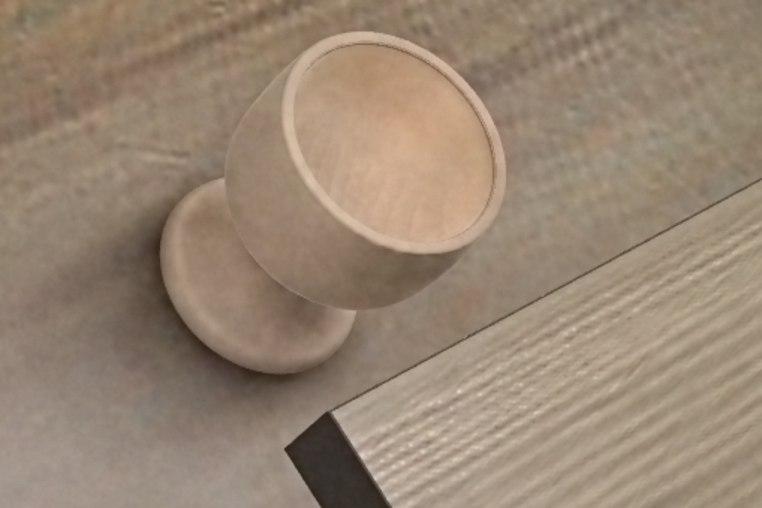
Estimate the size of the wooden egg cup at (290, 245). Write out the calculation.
Physical size ≈ 7.2 cm
Opposite edges: (198, 338), (460, 76)
Size in pixels = √((460 - 198)² + (338 - 76)²) = 371 px
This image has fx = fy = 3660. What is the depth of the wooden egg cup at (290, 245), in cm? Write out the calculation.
Distance = focal length · physical size / size in pixels = 3660 · 7.2 / 371 = 71.0 cm
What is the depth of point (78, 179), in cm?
71.1
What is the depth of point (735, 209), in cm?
60.6
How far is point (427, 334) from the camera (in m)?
0.734
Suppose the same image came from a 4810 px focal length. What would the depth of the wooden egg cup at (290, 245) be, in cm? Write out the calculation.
Distance = focal length · physical size / size in pixels = 4810 · 7.2 / 371 = 93.3 cm
